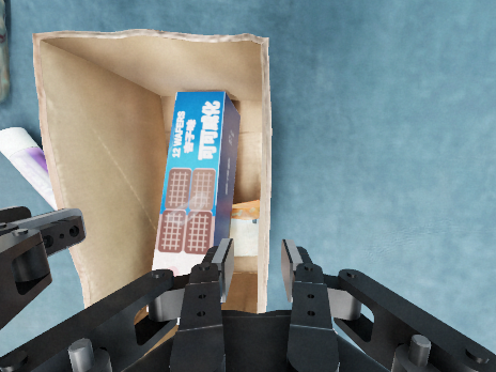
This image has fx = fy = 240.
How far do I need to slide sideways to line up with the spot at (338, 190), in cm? 10.2 centimetres to the right
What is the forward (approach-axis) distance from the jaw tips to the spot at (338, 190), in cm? ~16.3 centimetres
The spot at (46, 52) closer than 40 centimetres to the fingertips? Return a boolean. true
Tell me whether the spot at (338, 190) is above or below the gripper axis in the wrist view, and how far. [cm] 1.3 centimetres up
